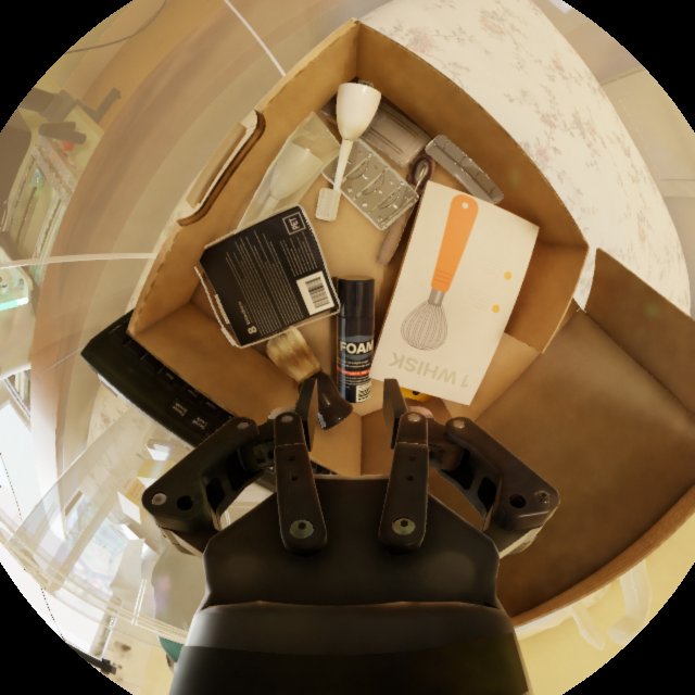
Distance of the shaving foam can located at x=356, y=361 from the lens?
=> Roughly 10.2 inches
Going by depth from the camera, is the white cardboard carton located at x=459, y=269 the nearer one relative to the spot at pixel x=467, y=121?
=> No
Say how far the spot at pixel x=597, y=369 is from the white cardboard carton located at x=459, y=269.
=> Roughly 7.3 inches
